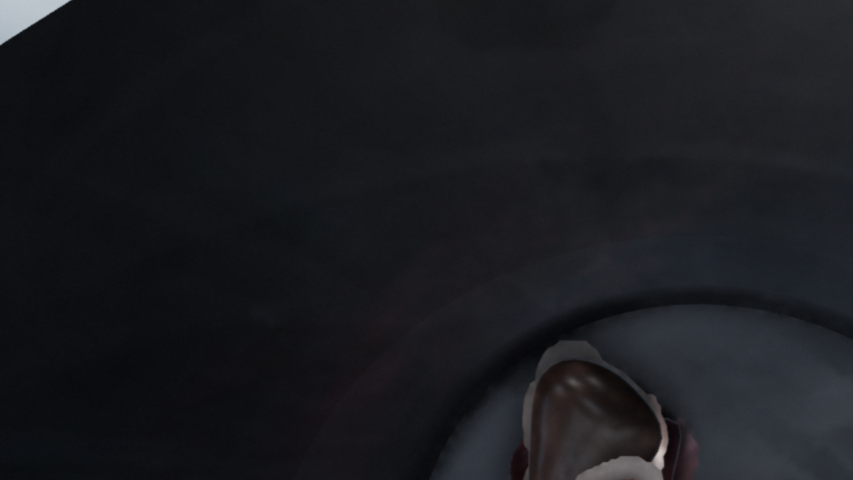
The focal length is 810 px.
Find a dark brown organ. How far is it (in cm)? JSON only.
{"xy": [570, 440], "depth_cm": 24.7}
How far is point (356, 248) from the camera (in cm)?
17.6
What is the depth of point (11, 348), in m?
0.136
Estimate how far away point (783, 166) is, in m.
0.157
